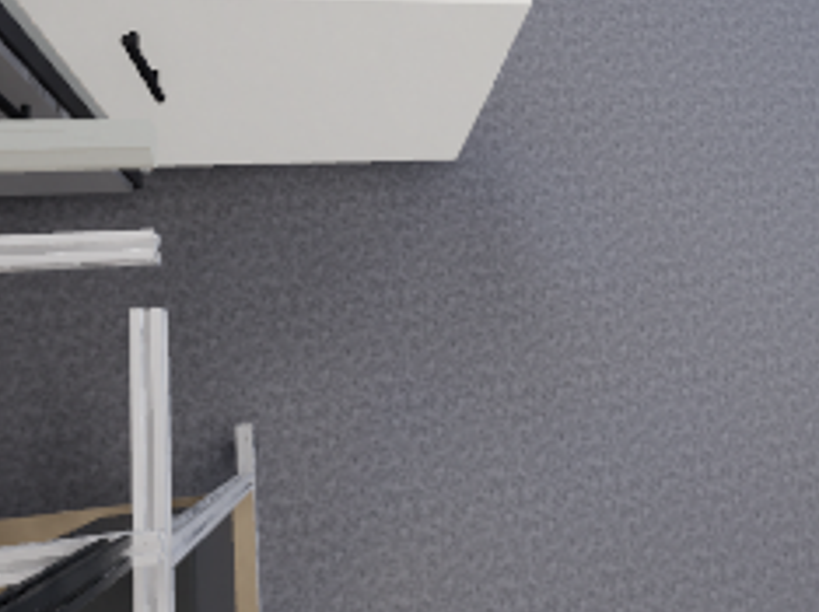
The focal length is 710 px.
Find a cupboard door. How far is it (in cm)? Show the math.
Position in the image: (344, 85)
Opposite edges: (70, 69), (492, 82)
Apparent span = sqrt((492 - 70)^2 + (82 - 69)^2) = 422 px
Physical span: about 45.6 cm
Depth = focal length * physical span / apparent span = 710 * 45.6 / 422 = 76.7 cm
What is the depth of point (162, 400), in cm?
47.4
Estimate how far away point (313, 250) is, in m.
1.09
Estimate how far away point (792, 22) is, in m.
1.36
